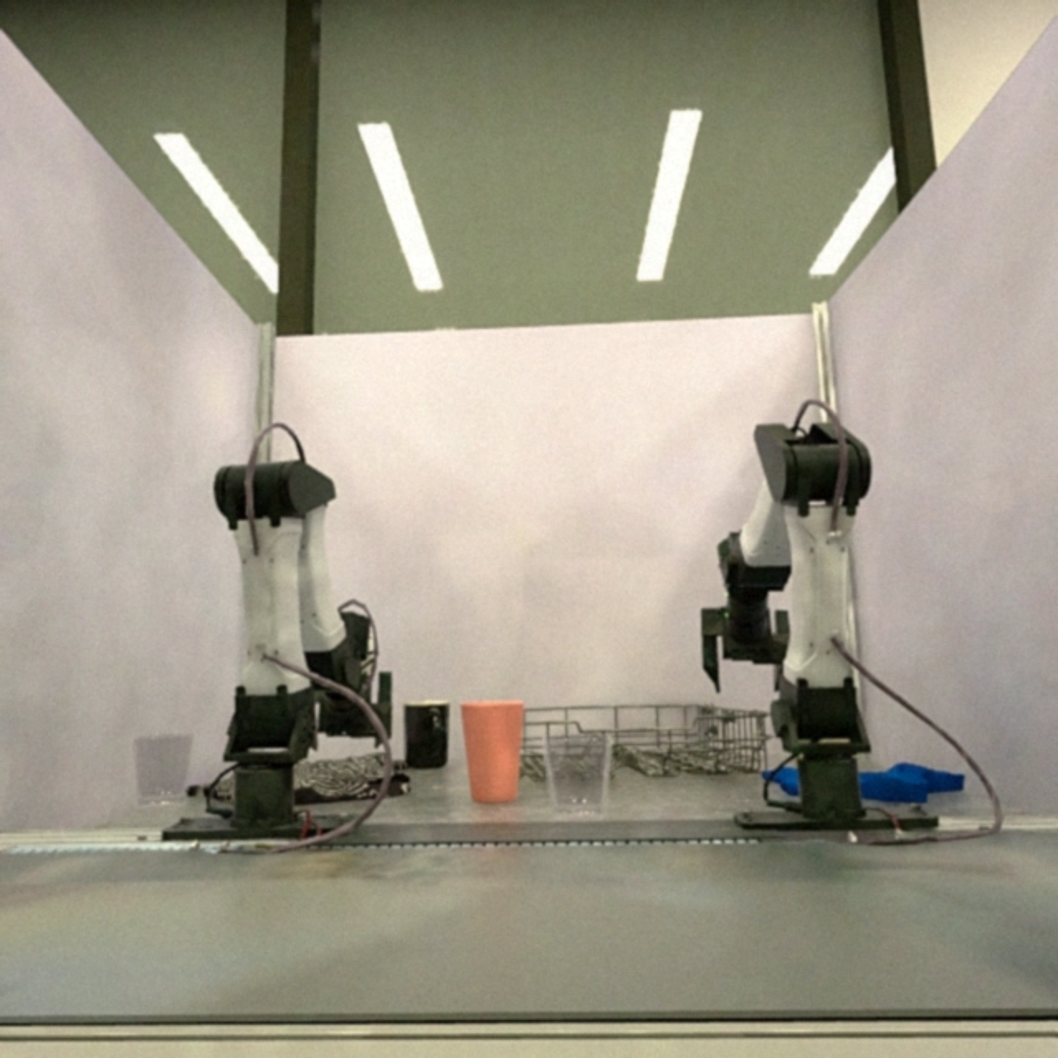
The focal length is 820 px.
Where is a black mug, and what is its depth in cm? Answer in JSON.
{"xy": [420, 751], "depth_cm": 146.8}
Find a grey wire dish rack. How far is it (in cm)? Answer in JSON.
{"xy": [528, 766], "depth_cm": 146.6}
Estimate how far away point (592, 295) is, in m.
1.998
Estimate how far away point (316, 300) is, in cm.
202.5
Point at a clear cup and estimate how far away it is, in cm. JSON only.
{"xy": [571, 761], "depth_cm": 95.8}
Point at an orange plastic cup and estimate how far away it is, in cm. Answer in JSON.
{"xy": [493, 766], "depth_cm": 109.2}
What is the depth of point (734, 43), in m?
2.094
